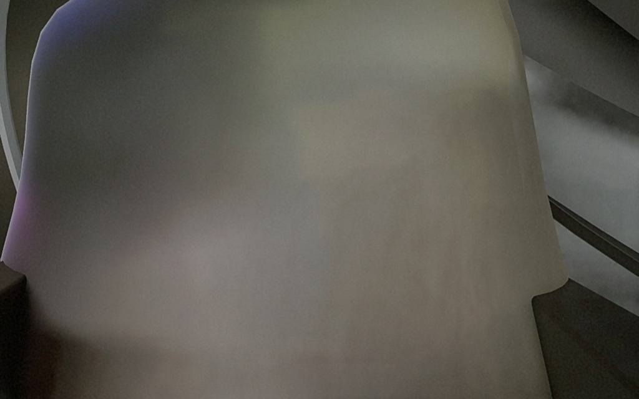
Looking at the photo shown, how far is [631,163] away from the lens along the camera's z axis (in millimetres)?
222

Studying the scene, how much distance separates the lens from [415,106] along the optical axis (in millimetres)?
91

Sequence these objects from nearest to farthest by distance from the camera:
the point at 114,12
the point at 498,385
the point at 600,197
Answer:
the point at 498,385 < the point at 114,12 < the point at 600,197

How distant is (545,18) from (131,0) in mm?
108

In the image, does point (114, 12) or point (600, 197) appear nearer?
point (114, 12)

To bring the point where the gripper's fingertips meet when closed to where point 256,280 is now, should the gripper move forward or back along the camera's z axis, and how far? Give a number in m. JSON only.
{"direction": "back", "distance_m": 0.026}

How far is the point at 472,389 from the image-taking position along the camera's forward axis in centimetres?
8.2

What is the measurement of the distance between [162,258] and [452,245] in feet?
0.121

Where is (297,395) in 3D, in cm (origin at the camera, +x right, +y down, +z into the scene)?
(-0.3, 2.4, 8.4)

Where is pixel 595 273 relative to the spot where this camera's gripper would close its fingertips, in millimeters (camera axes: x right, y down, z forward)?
(96, 11, 105)

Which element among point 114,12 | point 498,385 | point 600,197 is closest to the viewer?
point 498,385

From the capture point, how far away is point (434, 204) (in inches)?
3.47

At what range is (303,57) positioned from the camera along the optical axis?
3.75 inches

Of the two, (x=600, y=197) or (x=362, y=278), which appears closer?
(x=362, y=278)

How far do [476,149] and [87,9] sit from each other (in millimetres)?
63

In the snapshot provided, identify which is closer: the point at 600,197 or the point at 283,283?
the point at 283,283

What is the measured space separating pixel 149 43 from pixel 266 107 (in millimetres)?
21

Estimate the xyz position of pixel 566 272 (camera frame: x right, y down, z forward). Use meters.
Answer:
(0.033, 0.010, 0.093)

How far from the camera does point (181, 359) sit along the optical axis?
3.39 inches

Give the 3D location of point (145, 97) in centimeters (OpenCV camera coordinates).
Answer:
(-2.4, -1.4, 9.7)

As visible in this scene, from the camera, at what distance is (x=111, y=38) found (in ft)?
0.333

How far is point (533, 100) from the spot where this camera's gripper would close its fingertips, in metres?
0.147

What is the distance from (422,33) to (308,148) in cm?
2.3

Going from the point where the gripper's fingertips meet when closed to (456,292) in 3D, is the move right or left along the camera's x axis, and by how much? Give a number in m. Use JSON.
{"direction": "right", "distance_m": 0.026}

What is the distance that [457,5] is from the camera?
97 millimetres

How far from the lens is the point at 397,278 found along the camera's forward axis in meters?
0.086
